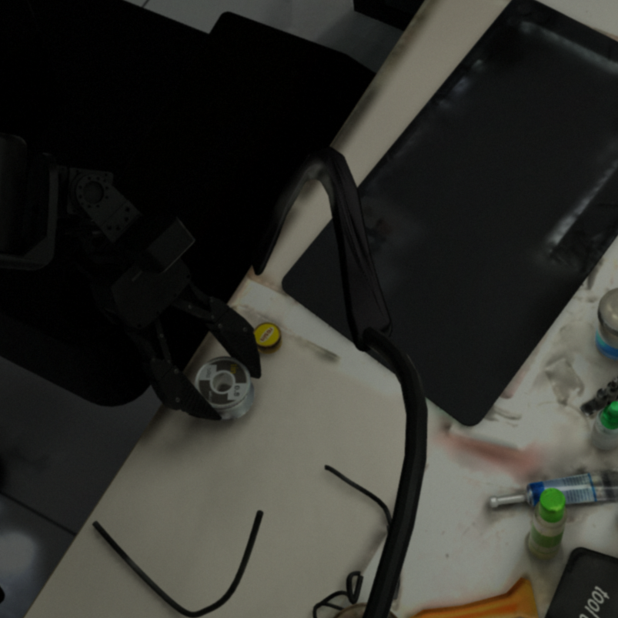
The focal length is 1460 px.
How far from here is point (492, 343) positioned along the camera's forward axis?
1.505 meters

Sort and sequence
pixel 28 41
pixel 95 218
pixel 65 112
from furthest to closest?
1. pixel 65 112
2. pixel 28 41
3. pixel 95 218

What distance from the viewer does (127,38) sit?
92.72 inches

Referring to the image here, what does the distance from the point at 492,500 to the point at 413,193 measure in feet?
1.208

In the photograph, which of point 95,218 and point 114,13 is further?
point 114,13

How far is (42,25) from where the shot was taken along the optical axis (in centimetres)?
238.2

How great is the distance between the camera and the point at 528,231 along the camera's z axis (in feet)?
5.138

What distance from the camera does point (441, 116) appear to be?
5.400ft

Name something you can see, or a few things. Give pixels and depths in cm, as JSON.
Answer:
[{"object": "black work mat", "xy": [538, 133], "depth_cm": 162.5}, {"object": "solder wire spool", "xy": [221, 372], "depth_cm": 146.0}, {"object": "black case", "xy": [602, 593], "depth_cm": 135.8}]

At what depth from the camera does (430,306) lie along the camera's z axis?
60.29 inches

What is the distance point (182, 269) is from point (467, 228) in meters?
0.344

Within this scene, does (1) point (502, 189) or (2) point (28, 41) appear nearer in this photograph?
(1) point (502, 189)

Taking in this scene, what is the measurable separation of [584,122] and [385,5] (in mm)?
1130

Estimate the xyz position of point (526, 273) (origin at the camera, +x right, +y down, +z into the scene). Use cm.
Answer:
(22.8, -3.7, 154.2)

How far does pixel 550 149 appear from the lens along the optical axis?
63.52 inches

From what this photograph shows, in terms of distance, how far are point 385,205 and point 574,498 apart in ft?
1.270

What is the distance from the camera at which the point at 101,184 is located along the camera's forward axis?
1330 mm

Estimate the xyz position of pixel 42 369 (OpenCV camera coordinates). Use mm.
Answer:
(-416, 95, 2277)
